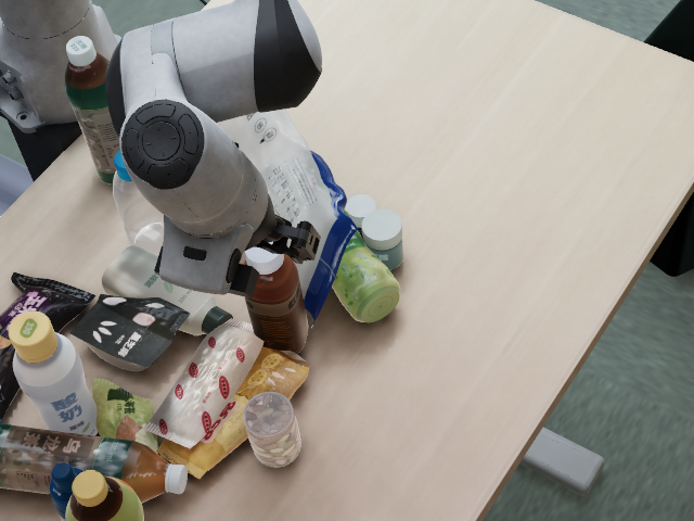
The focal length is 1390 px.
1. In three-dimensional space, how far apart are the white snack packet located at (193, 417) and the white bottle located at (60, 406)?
0.14m
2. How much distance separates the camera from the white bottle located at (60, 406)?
1.43m
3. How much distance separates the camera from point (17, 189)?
2.17m
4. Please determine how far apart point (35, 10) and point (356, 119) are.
0.41m
